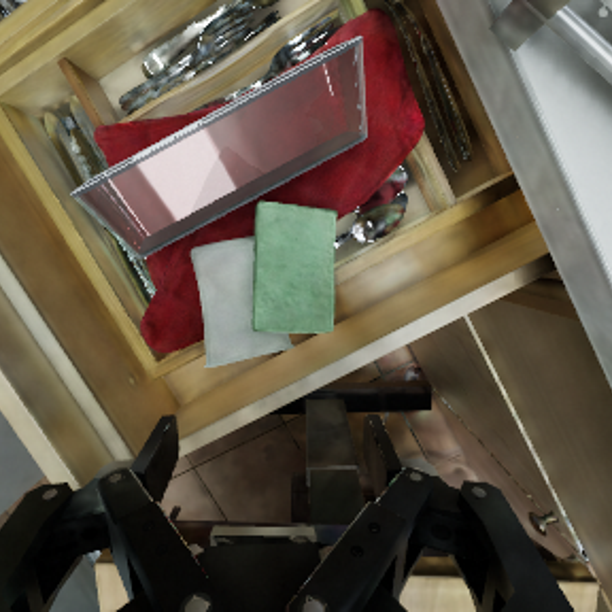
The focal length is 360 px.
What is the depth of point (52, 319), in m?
0.294
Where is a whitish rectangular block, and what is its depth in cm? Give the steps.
Position in the image: (234, 266)
Edges: (222, 242), (250, 359)
Size in the image = √((250 − 222)² + (359 − 242)²) = 120 px
True size ≈ 10.3 cm
Depth = focal length × true size / size in the image = 360 × 10.3 / 120 = 30.9 cm
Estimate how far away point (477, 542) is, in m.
0.112
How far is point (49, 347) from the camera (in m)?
0.289
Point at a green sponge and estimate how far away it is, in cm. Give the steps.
Position in the image: (292, 294)
Edges: (292, 333), (296, 204)
Size in the image = √((296 − 292)² + (333 − 204)²) = 129 px
True size ≈ 10.9 cm
Depth = focal length × true size / size in the image = 360 × 10.9 / 129 = 30.4 cm
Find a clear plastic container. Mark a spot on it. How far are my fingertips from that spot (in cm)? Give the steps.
Where the fingertips would meet: at (271, 418), depth ≈ 17.9 cm
Clear plastic container: at (154, 202), depth ≈ 25.7 cm
Ahead = object depth − fingertip depth = 25.7 − 17.9 = 7.8 cm
Right of the fingertips ≈ -8.7 cm
Down from the fingertips ≈ -12.8 cm
Straight-line distance = √(ahead² + right² + down²) = √(7.8² + (-8.7)² + (-12.8)²) = 17.3 cm
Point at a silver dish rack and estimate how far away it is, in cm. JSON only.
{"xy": [521, 28], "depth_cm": 14.4}
